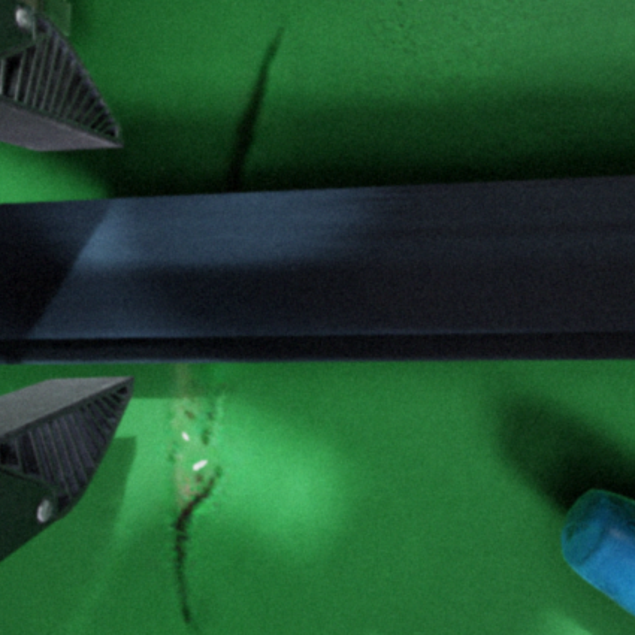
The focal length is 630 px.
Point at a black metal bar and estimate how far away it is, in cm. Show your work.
Position in the image: (608, 260)
Edge pixels: (331, 188), (335, 334)
Size in the image = sqrt((335 - 331)^2 + (334 - 188)^2) = 146 px
Real size ≈ 4.3 cm
Distance = focal length * real size / size in the image = 630 * 4.3 / 146 = 18.6 cm
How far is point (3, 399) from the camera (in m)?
0.158
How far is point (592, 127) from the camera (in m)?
0.203
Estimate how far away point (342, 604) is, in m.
0.216
